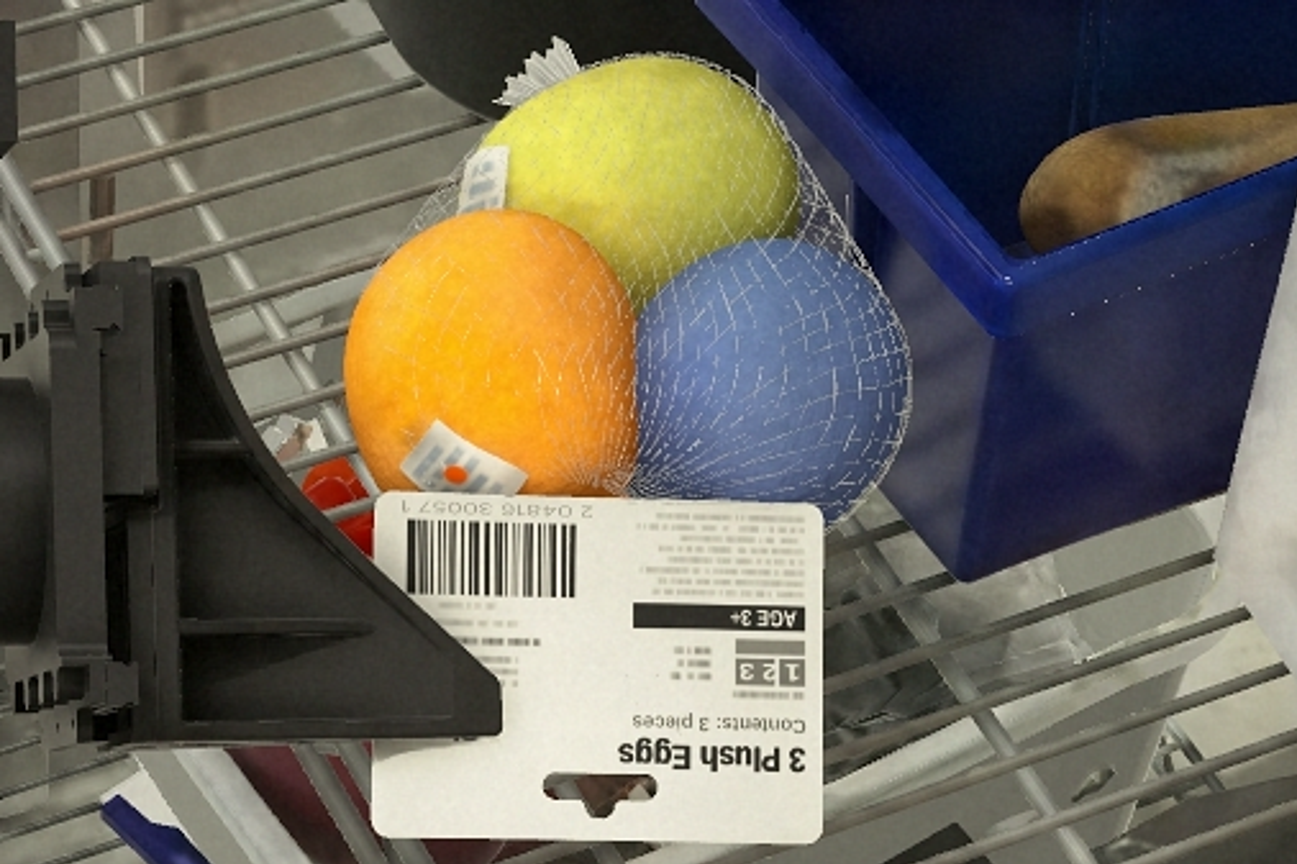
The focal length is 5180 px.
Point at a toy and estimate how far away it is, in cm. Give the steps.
Location: (621, 267)
Endpoints: (354, 435), (899, 444)
Size in the image = sqrt((899 - 354)^2 + (444 - 435)^2) = 545 px
Real size: about 12.5 cm
Depth = focal length * real size / size in the image = 5180 * 12.5 / 545 = 118.8 cm
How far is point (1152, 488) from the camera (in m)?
1.298
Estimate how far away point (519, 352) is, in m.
1.135
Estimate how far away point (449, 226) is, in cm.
116.3
